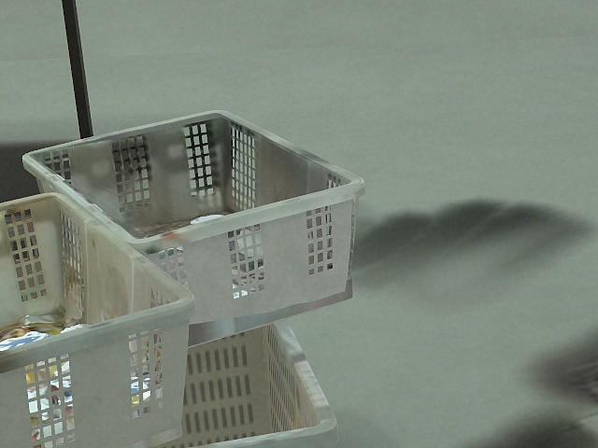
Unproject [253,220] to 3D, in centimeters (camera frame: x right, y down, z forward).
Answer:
(-5.8, -0.4, 177.2)

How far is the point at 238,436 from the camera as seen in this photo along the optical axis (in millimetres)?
2001

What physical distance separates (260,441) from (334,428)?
0.09 m

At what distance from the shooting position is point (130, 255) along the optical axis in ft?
5.48

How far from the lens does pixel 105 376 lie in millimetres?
1516

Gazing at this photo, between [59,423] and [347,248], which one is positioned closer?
[59,423]

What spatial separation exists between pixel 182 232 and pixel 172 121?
497 millimetres

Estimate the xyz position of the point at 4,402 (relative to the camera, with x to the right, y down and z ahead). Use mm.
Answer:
(-312, 190, 1466)

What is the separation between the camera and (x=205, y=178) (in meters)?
2.24

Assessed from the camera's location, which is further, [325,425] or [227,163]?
[227,163]

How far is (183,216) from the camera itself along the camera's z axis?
2237mm

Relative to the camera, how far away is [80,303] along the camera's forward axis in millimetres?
1873

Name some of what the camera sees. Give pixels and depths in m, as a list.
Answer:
- white basket (284,205): 1.787 m

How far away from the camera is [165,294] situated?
5.235 ft

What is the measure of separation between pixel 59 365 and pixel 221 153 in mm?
822

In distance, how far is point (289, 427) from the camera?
1831mm

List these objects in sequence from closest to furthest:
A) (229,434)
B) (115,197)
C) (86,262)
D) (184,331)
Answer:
(184,331) < (86,262) < (229,434) < (115,197)

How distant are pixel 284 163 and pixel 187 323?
0.57m
